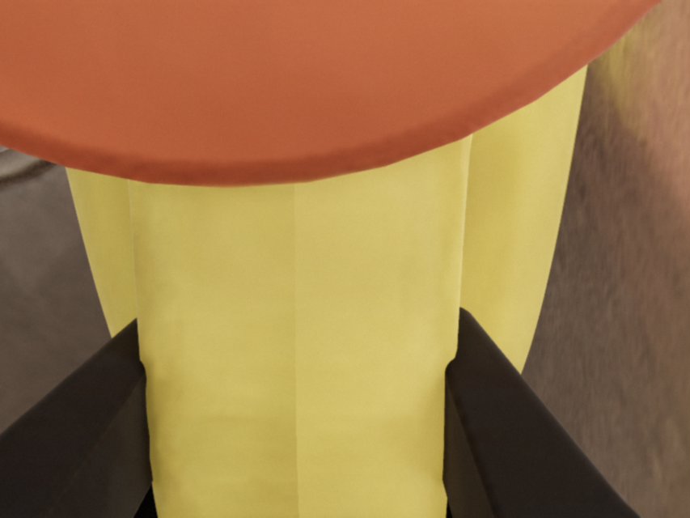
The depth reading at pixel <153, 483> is 6.9 cm.
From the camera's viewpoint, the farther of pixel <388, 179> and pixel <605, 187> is pixel <605, 187>.
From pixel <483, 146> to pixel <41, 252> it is 28.9 cm.
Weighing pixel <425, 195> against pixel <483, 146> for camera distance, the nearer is pixel <425, 195>.
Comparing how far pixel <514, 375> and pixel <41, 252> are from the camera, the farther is pixel <41, 252>.
